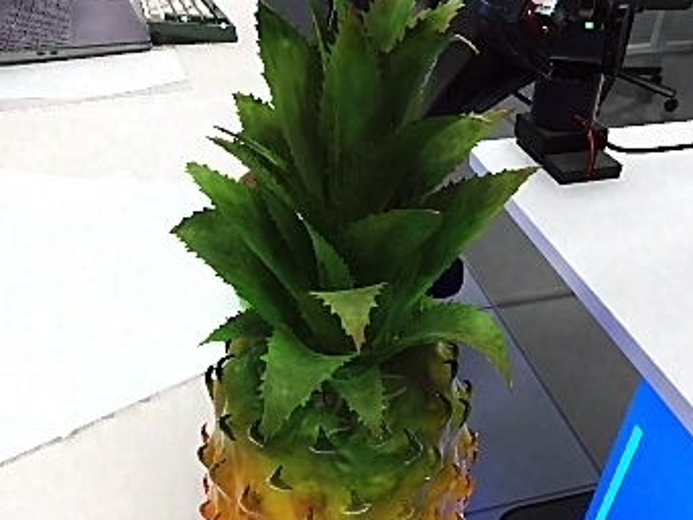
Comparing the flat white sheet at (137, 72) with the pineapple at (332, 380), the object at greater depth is the flat white sheet.
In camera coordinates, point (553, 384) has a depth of 133.3 cm.
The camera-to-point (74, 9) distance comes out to 107.4 cm.
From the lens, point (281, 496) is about 16.4 cm away.
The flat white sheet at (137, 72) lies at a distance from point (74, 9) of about 32.4 cm.
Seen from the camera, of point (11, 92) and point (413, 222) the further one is point (11, 92).
